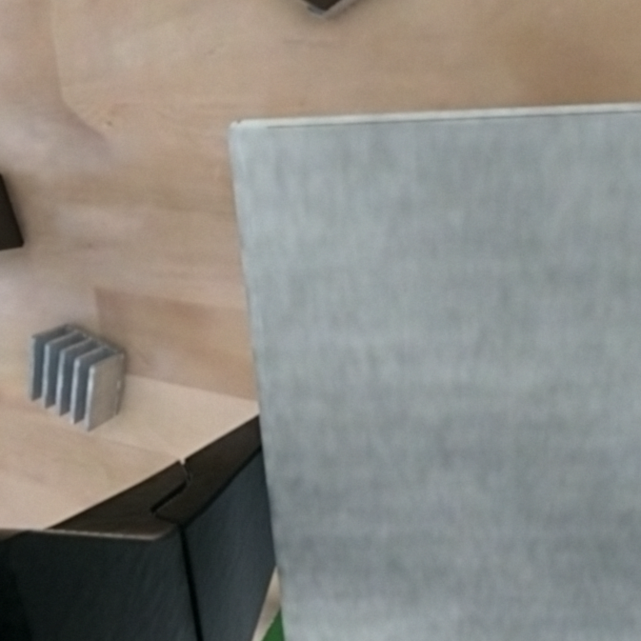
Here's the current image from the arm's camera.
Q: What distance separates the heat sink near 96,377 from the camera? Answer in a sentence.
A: The picture puts the heat sink near 96,377 at a depth of 26.5 cm.
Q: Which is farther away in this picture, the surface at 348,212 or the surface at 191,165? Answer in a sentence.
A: From the camera's viewpoint, the farther of the surface at 348,212 and the surface at 191,165 is the surface at 191,165.
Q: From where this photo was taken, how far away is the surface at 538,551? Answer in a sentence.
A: Measured from the camera, the surface at 538,551 is 7.0 cm away.
